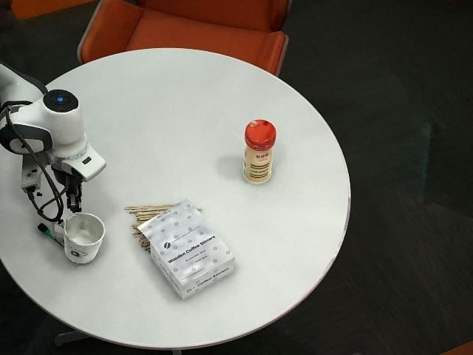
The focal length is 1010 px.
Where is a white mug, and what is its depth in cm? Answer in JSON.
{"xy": [86, 234], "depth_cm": 238.7}
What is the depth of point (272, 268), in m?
2.389
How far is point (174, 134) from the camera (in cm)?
260.9
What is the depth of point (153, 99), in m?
2.676
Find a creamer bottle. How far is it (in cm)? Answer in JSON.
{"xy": [260, 171], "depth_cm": 248.5}
